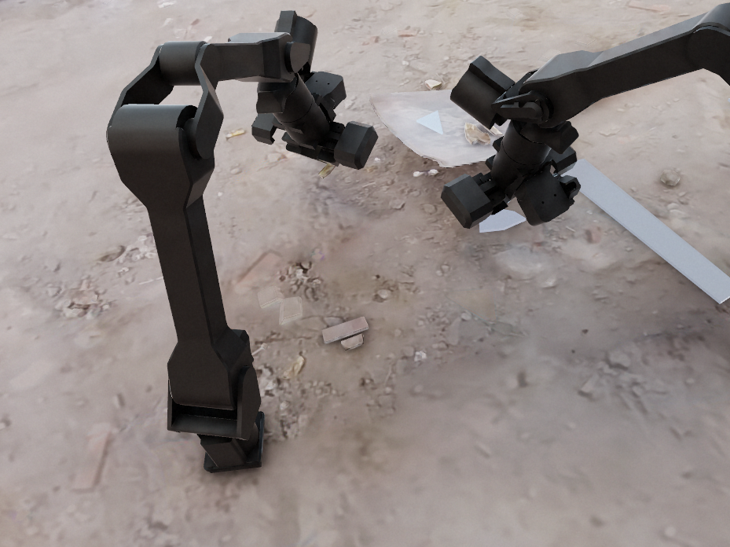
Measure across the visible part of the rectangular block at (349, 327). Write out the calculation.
Real span ≈ 6.0 cm
Endpoints: (322, 337), (366, 322)
Span in the image = √((366 - 322)² + (337 - 322)²) = 46 px
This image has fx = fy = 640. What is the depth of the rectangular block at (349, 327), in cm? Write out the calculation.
Depth = focal length × real span / span in the image = 640 × 6.0 / 46 = 83.5 cm
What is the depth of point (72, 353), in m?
0.868
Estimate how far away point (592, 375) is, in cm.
76.5
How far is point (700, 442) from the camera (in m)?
0.698
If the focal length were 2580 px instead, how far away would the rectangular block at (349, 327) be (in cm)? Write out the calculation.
Depth = focal length × real span / span in the image = 2580 × 6.0 / 46 = 336.5 cm
